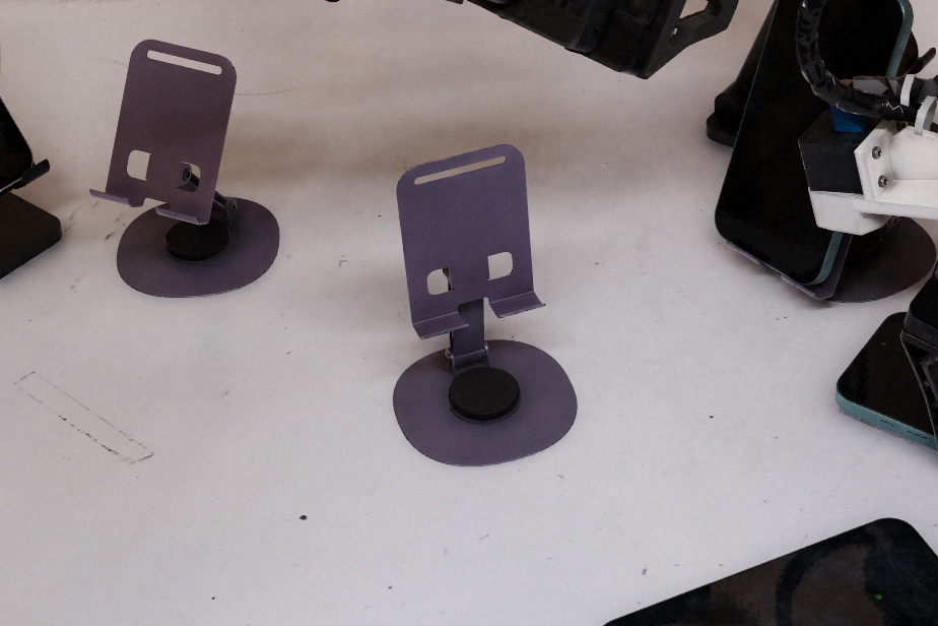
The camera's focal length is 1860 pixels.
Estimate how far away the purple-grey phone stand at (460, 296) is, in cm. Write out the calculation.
Actual size: about 14.2 cm
Edges: (431, 161), (498, 463)
Size in pixels = sqrt((498 - 431)^2 + (463 - 161)^2) = 309 px
Depth = focal length * actual size / size in pixels = 1860 * 14.2 / 309 = 85.5 cm
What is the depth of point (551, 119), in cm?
103.7
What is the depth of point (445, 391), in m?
0.866
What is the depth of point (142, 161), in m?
1.020
